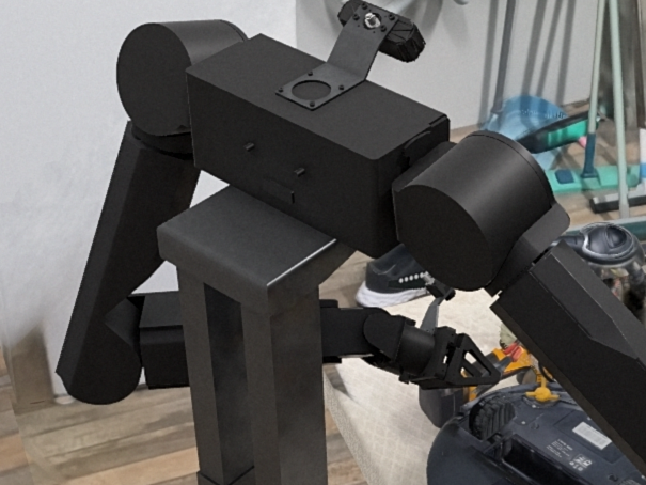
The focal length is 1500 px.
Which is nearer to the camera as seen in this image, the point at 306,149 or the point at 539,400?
the point at 306,149

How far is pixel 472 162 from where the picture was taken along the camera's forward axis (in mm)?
1385

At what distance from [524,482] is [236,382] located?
460mm

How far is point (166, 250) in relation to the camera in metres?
1.531

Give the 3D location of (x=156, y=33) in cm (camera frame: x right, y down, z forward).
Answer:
(-17.6, -22.1, 160.3)

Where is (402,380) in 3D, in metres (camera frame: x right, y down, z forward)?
(0.099, 0.173, 1.876)

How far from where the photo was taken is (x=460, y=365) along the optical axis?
1.829 meters

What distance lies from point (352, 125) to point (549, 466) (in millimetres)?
688

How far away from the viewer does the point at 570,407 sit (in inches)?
78.97

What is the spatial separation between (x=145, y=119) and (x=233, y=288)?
0.259m

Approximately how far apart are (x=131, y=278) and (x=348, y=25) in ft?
1.315

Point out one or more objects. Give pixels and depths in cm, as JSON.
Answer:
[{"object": "floor squeegee", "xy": [640, 102], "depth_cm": 371.1}]

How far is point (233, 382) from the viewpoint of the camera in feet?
5.373

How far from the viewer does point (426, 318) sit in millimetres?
1868

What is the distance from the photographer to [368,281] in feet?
11.200

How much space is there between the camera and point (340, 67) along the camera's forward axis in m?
1.527

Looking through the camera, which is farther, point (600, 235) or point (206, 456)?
point (600, 235)

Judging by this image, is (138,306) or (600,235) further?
(600,235)
